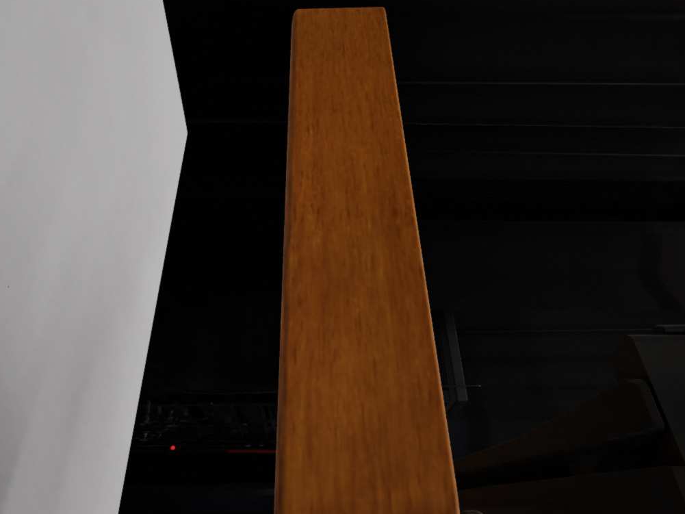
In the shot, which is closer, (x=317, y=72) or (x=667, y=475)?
(x=317, y=72)

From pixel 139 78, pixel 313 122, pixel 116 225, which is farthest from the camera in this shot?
pixel 139 78

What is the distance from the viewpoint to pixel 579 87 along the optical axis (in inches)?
69.62

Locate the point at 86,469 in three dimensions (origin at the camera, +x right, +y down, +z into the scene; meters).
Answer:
(-0.164, 0.136, 0.407)

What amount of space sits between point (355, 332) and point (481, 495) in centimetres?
14.6

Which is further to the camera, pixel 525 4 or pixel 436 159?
pixel 436 159

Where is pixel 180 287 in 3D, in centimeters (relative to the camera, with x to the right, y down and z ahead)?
(-46.7, 8.9, 182.9)

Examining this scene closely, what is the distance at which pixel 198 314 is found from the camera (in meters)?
1.89

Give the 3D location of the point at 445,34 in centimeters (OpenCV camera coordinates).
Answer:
(26.3, -56.9, 162.4)

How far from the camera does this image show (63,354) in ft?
1.21

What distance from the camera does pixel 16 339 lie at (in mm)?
310

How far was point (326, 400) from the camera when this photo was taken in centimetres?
7.7

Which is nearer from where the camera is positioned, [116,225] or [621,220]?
[116,225]

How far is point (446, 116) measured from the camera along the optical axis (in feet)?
5.85

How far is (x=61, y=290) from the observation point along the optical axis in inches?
14.42

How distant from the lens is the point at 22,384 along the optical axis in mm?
317

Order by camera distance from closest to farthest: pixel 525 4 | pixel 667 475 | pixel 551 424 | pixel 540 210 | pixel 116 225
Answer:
1. pixel 667 475
2. pixel 551 424
3. pixel 116 225
4. pixel 525 4
5. pixel 540 210

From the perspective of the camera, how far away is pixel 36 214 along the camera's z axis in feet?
1.09

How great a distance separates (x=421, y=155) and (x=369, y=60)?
1.88 m

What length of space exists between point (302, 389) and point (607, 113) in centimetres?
193.7

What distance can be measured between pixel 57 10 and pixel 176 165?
327 mm

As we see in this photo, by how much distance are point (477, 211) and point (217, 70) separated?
771 mm

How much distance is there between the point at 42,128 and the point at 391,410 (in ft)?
1.06
